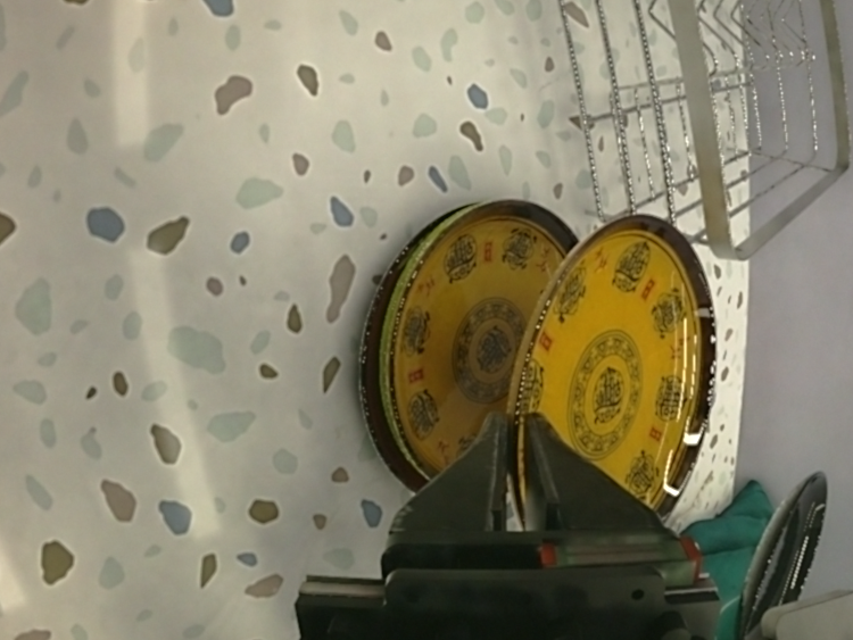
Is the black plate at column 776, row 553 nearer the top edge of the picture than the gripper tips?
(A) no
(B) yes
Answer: A
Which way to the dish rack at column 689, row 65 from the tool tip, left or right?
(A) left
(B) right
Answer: B
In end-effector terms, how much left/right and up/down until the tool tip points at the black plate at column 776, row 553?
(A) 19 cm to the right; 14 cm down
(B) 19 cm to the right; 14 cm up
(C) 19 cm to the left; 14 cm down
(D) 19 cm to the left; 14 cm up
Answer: A
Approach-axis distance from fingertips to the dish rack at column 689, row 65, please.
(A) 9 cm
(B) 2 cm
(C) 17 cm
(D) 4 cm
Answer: A
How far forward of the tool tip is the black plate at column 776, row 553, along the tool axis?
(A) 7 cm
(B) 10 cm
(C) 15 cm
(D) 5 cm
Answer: C
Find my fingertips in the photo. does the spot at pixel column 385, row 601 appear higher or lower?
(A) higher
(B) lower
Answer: B
